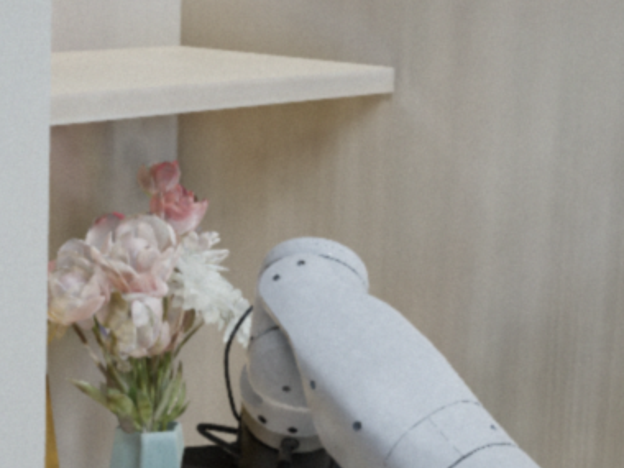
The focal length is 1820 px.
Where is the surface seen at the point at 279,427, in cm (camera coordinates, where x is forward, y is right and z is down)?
(124.3, -2.2, 13.2)

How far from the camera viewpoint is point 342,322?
45.17 inches

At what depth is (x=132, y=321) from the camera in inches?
58.67

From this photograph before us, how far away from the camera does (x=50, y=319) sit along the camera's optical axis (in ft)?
4.808

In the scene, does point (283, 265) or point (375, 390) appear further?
point (283, 265)

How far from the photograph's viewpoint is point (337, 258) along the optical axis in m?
1.223

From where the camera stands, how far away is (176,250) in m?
1.462

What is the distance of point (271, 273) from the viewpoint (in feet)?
3.916

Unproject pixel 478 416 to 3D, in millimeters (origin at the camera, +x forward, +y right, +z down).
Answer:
(1095, 100, 109)

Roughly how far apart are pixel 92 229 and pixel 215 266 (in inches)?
4.98

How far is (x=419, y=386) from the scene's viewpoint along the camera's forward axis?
1102 mm

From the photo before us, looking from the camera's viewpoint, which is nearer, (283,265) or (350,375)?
(350,375)

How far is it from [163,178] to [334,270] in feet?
1.241

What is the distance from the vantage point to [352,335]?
44.78 inches

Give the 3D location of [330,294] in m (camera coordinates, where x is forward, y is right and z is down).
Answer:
(1.166, 0.012, 0.039)

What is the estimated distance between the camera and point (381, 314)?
1149mm

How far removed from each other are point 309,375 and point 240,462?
206mm

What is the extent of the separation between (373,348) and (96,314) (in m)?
0.433

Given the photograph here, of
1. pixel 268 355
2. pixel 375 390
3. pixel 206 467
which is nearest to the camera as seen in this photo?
pixel 375 390

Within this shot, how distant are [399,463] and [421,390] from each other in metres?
0.048

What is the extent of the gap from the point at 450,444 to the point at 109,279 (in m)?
0.469

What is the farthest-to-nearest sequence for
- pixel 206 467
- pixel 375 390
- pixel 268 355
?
pixel 206 467, pixel 268 355, pixel 375 390
